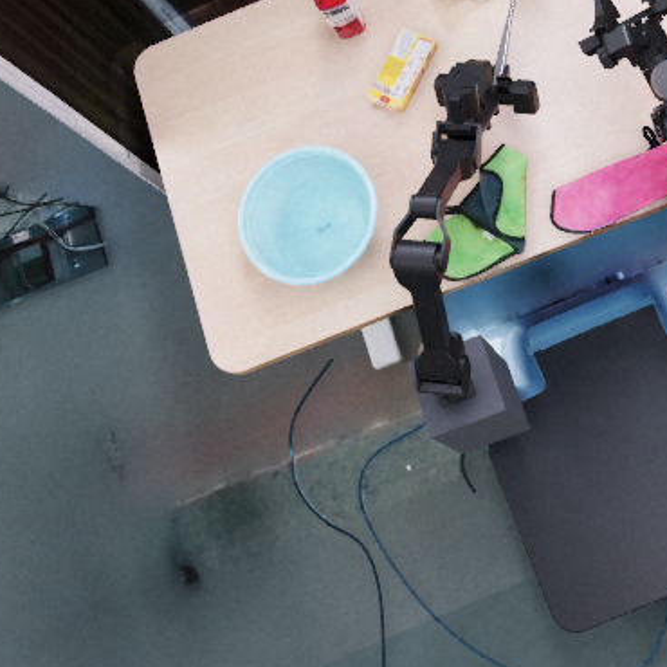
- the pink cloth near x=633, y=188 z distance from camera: 7.0 ft.
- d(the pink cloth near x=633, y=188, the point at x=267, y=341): 2.3 ft.
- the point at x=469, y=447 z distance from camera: 7.9 ft.
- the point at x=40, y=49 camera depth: 7.7 ft.
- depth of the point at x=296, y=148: 7.4 ft.
